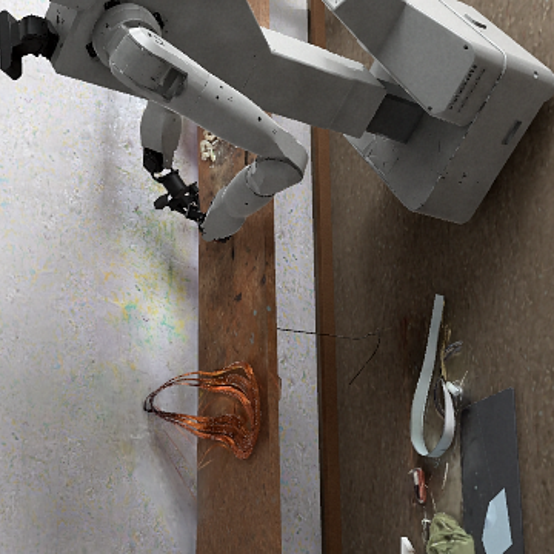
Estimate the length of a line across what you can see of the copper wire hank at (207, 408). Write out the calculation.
True span ~ 23.4 cm
Endpoints: (194, 435), (229, 364)
Span in pixels = sqrt((229 - 194)**2 + (435 - 364)**2) = 79 px
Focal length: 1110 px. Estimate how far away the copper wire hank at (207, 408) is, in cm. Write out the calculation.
Distance = focal length * true span / span in pixels = 1110 * 23.4 / 79 = 328.8 cm
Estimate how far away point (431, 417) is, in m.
3.210
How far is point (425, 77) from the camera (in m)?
2.868
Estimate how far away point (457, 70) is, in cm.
282.6
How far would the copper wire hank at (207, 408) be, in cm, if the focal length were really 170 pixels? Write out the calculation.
Distance = focal length * true span / span in pixels = 170 * 23.4 / 79 = 50.4 cm
